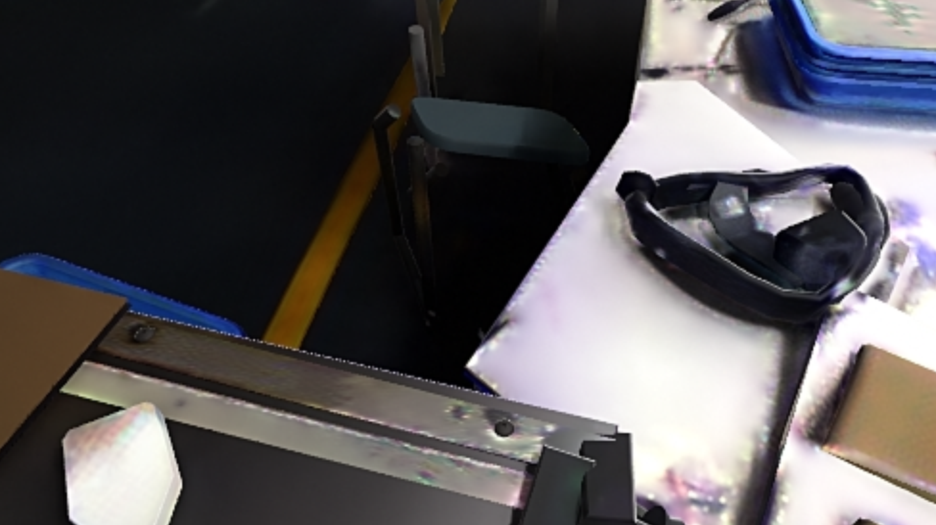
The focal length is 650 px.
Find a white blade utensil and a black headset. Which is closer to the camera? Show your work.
White blade utensil: pixel (142, 487), depth ≈ 25.2 cm
Black headset: pixel (858, 211), depth ≈ 46.9 cm
Compare the depths: 25.2 < 46.9
Closer: white blade utensil
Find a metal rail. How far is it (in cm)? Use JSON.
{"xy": [234, 357], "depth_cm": 30.4}
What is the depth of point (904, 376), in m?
0.383
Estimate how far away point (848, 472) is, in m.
0.357
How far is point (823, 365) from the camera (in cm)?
39.8
